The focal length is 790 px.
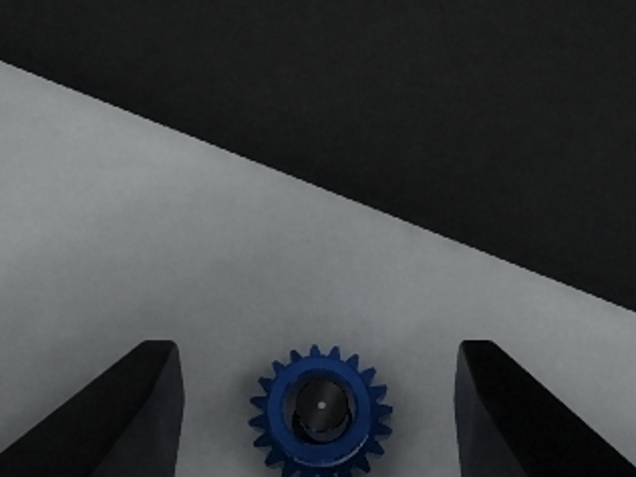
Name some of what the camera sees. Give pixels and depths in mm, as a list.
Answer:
- small blue gear [337,455]: 107 mm

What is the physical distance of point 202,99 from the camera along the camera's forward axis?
0.16 meters

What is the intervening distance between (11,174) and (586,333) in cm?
10.6

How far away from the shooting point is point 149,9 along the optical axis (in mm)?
165

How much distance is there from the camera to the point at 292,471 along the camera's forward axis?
0.12m

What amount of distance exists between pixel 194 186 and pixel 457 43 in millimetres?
61

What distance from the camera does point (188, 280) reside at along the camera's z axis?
0.14 m

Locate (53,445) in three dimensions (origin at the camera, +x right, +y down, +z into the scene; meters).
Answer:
(-0.025, 0.020, 0.074)

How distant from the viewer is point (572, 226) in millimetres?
147

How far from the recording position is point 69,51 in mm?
162

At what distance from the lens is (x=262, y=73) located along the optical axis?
15.9 centimetres

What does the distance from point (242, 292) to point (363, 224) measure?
25 millimetres

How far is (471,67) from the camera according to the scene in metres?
0.16

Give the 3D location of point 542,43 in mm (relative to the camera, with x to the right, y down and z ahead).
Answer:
(45, -39, 160)
